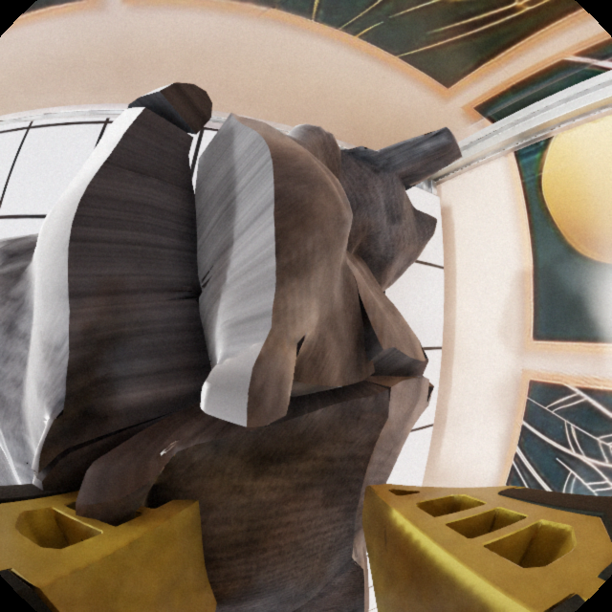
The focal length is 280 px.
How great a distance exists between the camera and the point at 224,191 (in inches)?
2.10

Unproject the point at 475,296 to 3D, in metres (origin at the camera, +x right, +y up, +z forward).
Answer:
(0.210, 0.011, 0.304)

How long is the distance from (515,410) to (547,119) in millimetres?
312

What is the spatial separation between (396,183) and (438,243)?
0.227 meters

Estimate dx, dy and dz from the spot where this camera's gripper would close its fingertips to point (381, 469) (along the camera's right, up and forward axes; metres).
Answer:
(0.030, -0.008, 0.027)

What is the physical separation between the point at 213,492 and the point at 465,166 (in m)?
0.406

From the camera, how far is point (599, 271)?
0.512 ft

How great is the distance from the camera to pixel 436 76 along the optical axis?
0.191m

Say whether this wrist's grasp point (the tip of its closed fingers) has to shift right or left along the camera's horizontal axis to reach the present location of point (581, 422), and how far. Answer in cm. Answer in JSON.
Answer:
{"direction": "right", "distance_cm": 26.2}

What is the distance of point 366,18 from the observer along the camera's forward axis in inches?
5.49

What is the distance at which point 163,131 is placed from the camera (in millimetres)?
52

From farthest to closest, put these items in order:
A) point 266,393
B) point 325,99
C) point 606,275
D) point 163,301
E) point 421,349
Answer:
point 325,99, point 606,275, point 421,349, point 163,301, point 266,393

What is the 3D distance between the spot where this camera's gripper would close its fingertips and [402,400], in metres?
0.042

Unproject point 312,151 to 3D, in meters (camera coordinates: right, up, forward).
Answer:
(0.002, 0.048, 0.079)

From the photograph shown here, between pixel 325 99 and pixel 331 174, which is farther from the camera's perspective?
pixel 325 99

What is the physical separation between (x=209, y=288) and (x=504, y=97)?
34.5cm

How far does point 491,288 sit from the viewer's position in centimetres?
28.1

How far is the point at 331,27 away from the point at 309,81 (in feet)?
0.249

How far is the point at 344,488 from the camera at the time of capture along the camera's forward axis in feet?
0.217

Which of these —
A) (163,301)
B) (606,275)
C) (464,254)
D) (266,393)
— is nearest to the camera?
(266,393)

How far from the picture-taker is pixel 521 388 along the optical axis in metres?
0.230

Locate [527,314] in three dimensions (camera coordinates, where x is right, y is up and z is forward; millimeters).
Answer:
(236, -9, 235)

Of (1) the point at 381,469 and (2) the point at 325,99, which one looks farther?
(2) the point at 325,99

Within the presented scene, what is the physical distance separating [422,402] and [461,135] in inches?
13.60

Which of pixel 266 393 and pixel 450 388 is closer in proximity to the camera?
pixel 266 393

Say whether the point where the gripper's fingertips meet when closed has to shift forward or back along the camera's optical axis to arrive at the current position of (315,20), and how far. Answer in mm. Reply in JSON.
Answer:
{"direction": "forward", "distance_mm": 85}

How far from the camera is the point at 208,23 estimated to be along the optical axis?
0.143 metres
